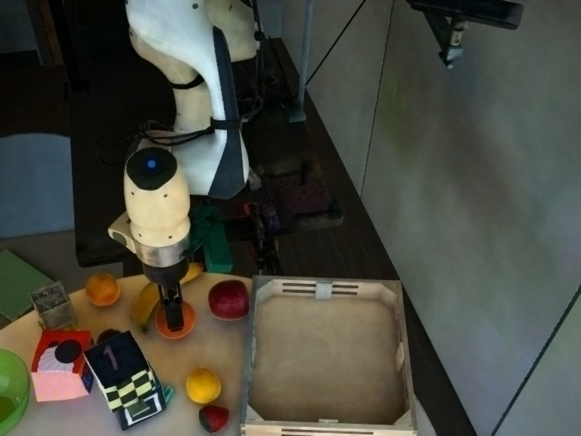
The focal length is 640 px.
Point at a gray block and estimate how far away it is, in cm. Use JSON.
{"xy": [48, 308], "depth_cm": 109.0}
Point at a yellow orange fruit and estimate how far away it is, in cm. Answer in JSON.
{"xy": [102, 291], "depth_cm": 118.8}
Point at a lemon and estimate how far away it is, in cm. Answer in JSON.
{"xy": [197, 390], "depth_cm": 105.9}
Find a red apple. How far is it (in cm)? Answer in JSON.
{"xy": [228, 306], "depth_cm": 115.9}
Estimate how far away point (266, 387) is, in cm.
111.3
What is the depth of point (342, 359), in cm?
115.5
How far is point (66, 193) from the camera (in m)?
2.102
